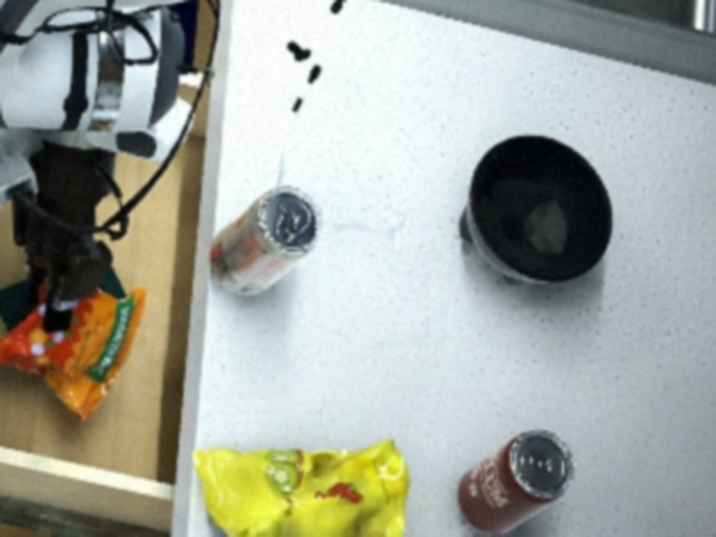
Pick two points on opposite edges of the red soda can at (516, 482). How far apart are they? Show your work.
Actual size: about 5.7 cm
Opposite edges: (495, 450), (536, 513)
Apparent size = sqrt((536 - 495)^2 + (513 - 450)^2) = 75 px
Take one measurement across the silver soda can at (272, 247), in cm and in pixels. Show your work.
Actual size: about 5.7 cm
Opposite edges: (242, 211), (289, 268)
Apparent size = sqrt((289 - 242)^2 + (268 - 211)^2) = 74 px
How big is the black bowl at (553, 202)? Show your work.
Actual size: about 12.2 cm
Opposite edges: (482, 157), (592, 267)
Apparent size = sqrt((592 - 482)^2 + (267 - 157)^2) = 156 px
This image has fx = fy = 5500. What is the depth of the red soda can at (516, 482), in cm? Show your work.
Depth = focal length * actual size / apparent size = 5500 * 5.7 / 75 = 418.0 cm
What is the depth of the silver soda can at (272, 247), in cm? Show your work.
Depth = focal length * actual size / apparent size = 5500 * 5.7 / 74 = 423.6 cm
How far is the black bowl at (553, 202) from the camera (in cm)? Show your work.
Depth = focal length * actual size / apparent size = 5500 * 12.2 / 156 = 430.1 cm
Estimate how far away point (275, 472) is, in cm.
421.5
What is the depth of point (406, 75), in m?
4.425
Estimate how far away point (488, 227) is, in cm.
437.9
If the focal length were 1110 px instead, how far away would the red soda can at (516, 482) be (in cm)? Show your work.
Depth = focal length * actual size / apparent size = 1110 * 5.7 / 75 = 84.4 cm
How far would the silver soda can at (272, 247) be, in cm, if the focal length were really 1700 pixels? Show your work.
Depth = focal length * actual size / apparent size = 1700 * 5.7 / 74 = 130.9 cm
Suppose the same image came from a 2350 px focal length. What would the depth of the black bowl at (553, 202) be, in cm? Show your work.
Depth = focal length * actual size / apparent size = 2350 * 12.2 / 156 = 183.8 cm
